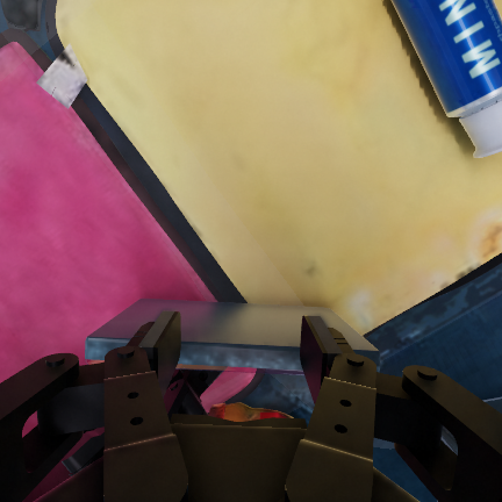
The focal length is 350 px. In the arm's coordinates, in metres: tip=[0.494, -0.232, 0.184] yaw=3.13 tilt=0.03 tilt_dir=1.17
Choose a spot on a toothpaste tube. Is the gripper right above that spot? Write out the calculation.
Toothpaste tube: pixel (440, 40)
Where the gripper would land: (243, 278)
Gap right in the picture ≈ 0.095 m
Gap up in the picture ≈ 0.136 m
Picture right, in the arm's axes = (cos(yaw), sin(yaw)) = (cos(3.13), sin(3.13)) = (-1.000, 0.012)
Picture up, in the arm's axes = (-sin(yaw), cos(yaw)) = (-0.012, -1.000)
Move = gap right × picture right + gap up × picture up = 0.095 × (-1.000, 0.012) + 0.136 × (-0.012, -1.000) = (-0.097, -0.135) m
New position = tip + move = (0.494, -0.232) + (-0.097, -0.135) = (0.397, -0.367) m
Distance to move = √((-0.097)² + (-0.135)²) = 0.166 m
Lined up (within 0.02 m)? 0.166 ≥ 0.02, so no
